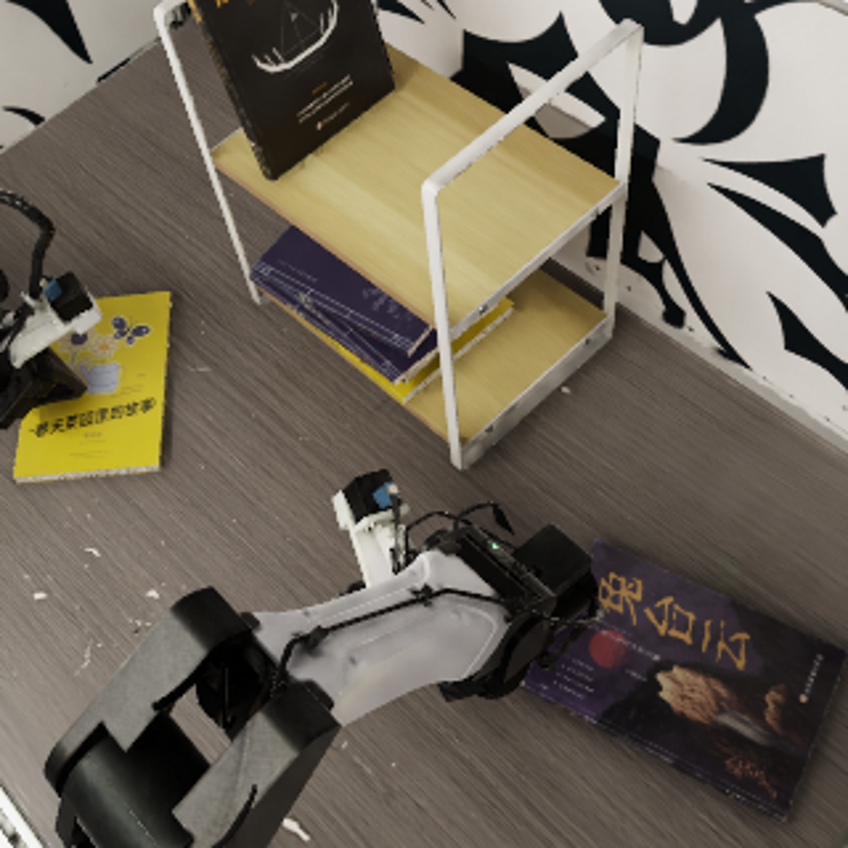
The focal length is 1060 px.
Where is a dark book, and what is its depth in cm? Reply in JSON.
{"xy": [722, 661], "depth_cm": 83.4}
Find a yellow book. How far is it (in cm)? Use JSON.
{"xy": [420, 380], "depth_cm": 96.6}
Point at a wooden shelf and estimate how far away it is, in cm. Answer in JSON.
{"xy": [404, 205], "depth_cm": 86.5}
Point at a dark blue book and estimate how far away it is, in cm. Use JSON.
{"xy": [356, 340], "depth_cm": 96.4}
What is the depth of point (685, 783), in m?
0.804
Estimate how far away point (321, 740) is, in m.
0.452
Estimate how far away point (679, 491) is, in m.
0.928
